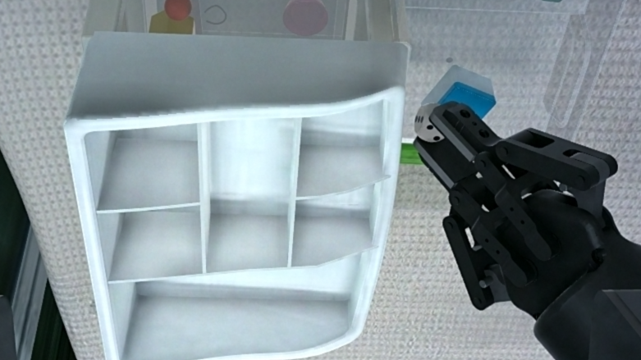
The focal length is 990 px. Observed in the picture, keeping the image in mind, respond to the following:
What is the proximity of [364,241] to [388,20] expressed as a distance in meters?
0.128

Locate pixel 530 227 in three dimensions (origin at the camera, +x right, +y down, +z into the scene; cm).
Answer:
(11.1, 2.5, 52.9)

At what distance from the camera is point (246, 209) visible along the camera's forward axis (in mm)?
553

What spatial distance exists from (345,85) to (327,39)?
3.3 cm

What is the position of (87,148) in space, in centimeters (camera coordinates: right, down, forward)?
(-10.5, -1.4, 44.5)

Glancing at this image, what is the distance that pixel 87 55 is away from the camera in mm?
455

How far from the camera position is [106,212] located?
47.7 centimetres

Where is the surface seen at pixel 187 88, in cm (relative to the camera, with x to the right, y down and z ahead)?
(-5.9, -4.1, 44.3)

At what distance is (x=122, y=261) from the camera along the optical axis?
528 millimetres

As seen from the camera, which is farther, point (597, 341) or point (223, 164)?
point (223, 164)

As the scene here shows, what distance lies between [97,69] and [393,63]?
0.446 feet

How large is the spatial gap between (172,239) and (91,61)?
0.415 ft

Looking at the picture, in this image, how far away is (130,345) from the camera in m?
0.589

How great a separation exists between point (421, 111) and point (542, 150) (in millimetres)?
86

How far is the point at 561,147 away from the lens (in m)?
0.521

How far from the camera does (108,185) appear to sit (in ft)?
1.597

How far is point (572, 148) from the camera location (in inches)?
20.49

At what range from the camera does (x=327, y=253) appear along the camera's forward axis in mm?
541

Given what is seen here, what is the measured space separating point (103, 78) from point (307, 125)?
0.362 feet
